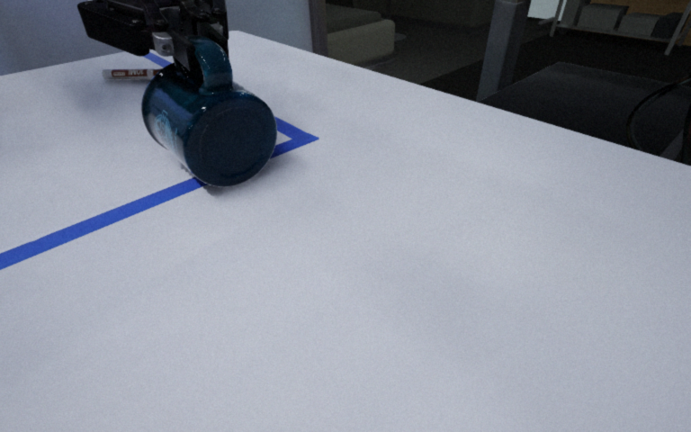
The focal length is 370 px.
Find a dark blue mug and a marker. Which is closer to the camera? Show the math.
Dark blue mug: at (227, 142), depth ≈ 34.7 cm
Marker: at (136, 76), depth ≈ 64.8 cm
Depths: 34.7 < 64.8
Closer: dark blue mug
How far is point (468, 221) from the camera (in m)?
0.327
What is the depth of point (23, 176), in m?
0.408
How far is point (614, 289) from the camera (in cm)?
26.4
